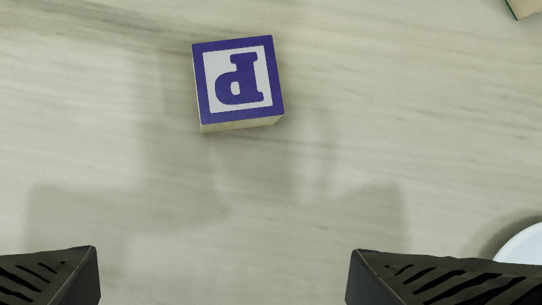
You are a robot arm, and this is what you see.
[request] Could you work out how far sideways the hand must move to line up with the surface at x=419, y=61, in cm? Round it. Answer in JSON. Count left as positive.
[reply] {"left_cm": -8}
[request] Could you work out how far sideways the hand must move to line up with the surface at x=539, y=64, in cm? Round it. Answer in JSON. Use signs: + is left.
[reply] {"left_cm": -14}
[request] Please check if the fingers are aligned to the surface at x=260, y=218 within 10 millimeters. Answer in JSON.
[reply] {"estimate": false}
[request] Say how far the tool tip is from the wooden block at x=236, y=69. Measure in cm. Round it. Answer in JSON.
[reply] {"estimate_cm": 8}
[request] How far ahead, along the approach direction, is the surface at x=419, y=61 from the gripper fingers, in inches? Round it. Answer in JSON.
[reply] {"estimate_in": 4}
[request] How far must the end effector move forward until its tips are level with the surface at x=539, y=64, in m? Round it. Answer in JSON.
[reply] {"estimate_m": 0.11}
